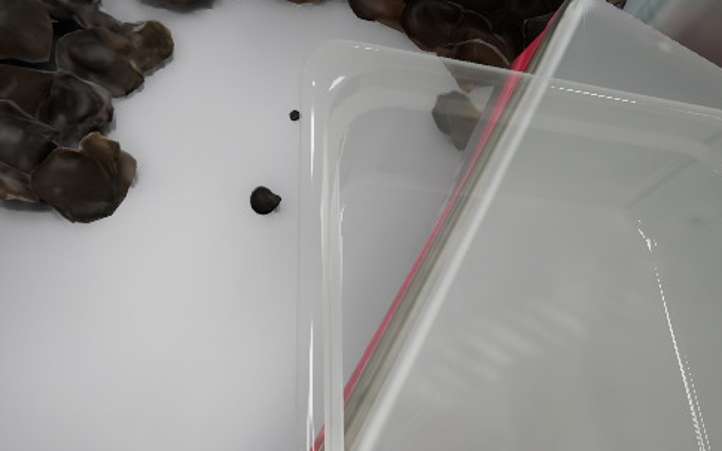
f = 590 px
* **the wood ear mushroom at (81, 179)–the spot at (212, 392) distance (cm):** 10.5
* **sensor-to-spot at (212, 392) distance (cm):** 23.8
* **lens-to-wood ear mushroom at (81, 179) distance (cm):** 24.4
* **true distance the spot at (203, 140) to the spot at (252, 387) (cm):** 11.8
